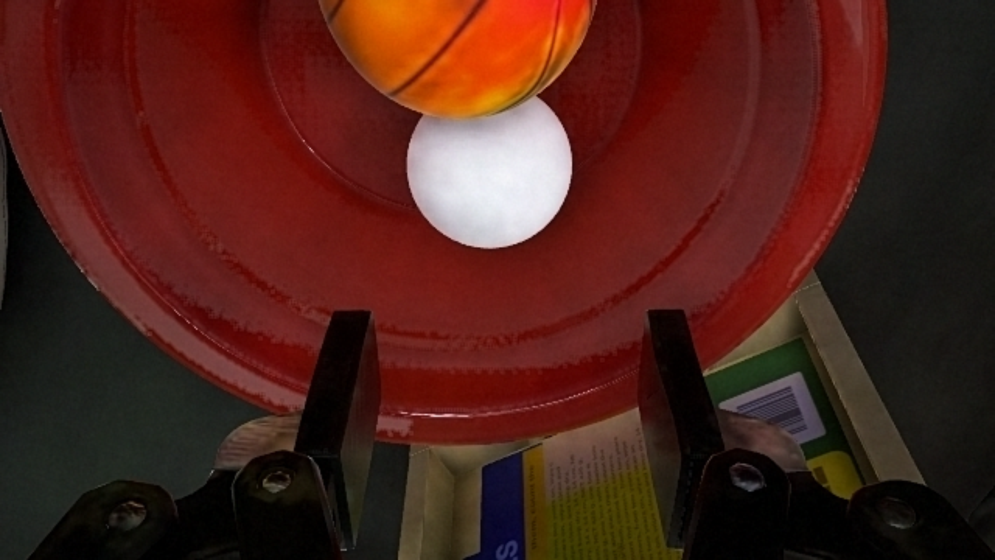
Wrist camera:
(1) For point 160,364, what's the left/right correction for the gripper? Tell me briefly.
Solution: Estimate: 10.9 cm to the left.
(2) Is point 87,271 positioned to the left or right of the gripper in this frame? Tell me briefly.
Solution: Left.
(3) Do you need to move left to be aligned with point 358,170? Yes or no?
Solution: yes
